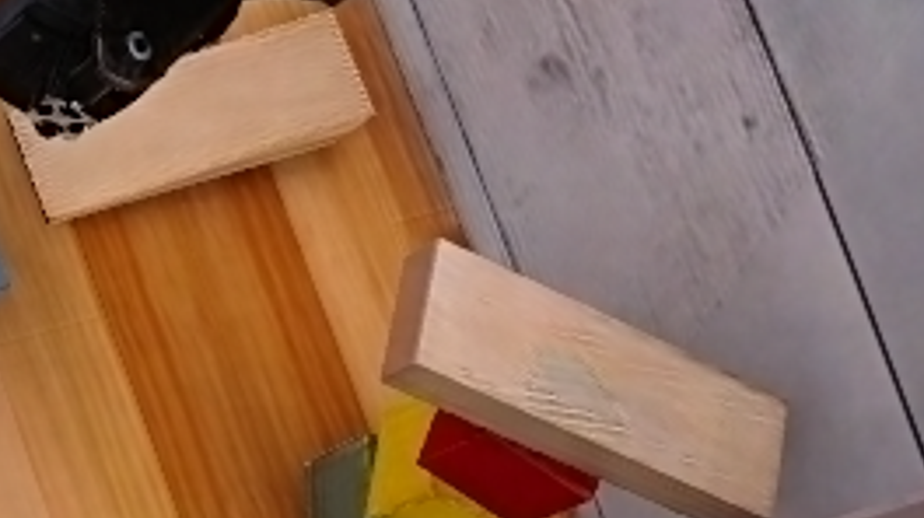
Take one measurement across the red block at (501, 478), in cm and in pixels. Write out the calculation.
Actual span ≈ 3.4 cm
Edges: (424, 444), (569, 508)
Span in the image = √((569 − 424)² + (508 − 444)²) = 158 px
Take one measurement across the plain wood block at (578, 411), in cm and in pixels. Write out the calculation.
Actual span ≈ 3.2 cm
Edges: (557, 461), (619, 321)
Span in the image = √((619 − 557)² + (461 − 321)²) = 153 px
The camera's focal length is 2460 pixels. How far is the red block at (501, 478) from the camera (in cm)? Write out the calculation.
Distance from the camera = focal length × actual span ÷ span in the image = 2460 × 3.4 ÷ 158 = 52.9 cm
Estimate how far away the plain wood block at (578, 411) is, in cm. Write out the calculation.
Distance from the camera = focal length × actual span ÷ span in the image = 2460 × 3.2 ÷ 153 = 51.5 cm
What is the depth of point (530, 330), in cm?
50.2
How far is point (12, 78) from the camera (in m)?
0.47
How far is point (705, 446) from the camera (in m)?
0.51
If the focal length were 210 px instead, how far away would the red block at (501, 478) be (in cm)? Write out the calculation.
Distance from the camera = focal length × actual span ÷ span in the image = 210 × 3.4 ÷ 158 = 4.5 cm
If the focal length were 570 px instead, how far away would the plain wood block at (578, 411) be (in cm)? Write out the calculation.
Distance from the camera = focal length × actual span ÷ span in the image = 570 × 3.2 ÷ 153 = 11.9 cm
